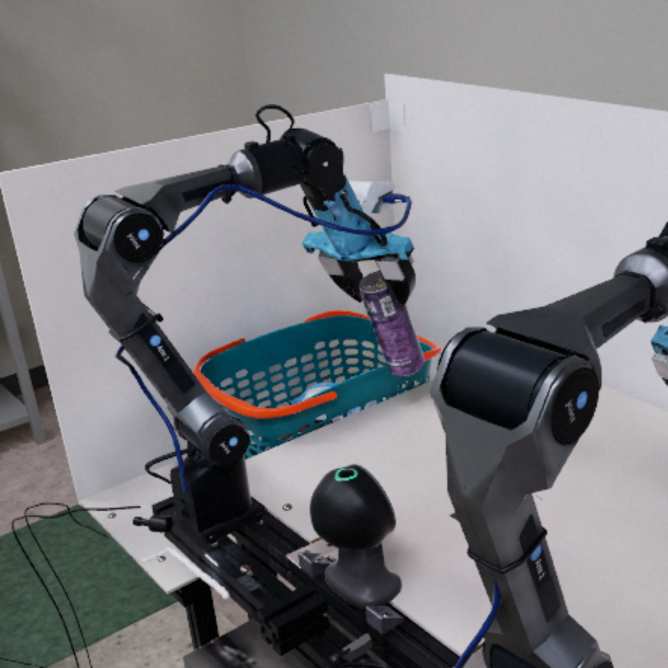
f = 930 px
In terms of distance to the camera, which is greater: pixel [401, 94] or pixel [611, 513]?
pixel [401, 94]
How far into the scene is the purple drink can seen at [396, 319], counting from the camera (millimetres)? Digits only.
1308
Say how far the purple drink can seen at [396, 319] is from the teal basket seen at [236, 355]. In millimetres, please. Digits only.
386
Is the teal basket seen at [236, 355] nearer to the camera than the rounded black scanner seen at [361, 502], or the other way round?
rounded black scanner
